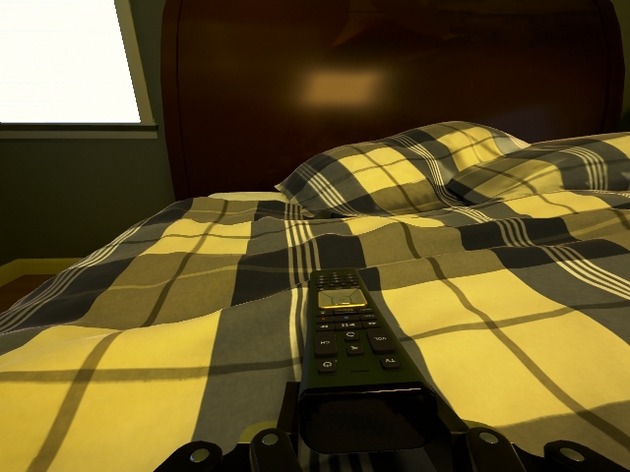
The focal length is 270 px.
camera proximity the remote seen at (366, 401) vs the surface at (625, 308) - the remote seen at (366, 401)
measured depth of the surface at (235, 353) - 8.1 in
the surface at (202, 285) distance from lens - 11.3 in
less depth (the surface at (80, 240) vs the surface at (54, 422)) - the surface at (54, 422)
the surface at (161, 454) depth value - 5.7 in
